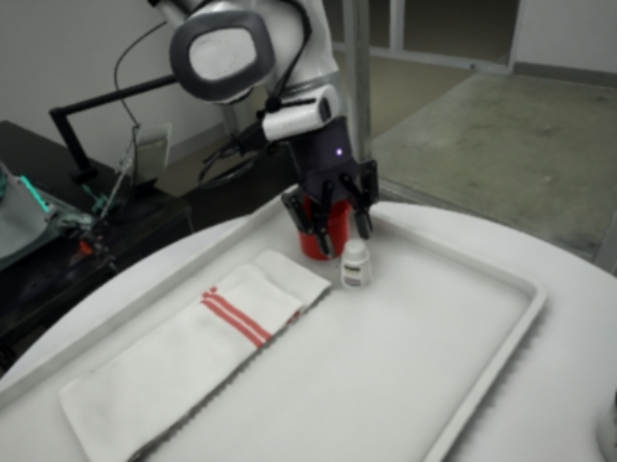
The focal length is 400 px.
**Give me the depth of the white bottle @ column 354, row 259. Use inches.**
21.9in

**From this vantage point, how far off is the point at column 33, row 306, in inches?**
24.8in

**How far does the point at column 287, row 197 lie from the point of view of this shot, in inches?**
19.4in

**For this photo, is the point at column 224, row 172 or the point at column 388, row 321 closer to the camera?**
The point at column 388, row 321

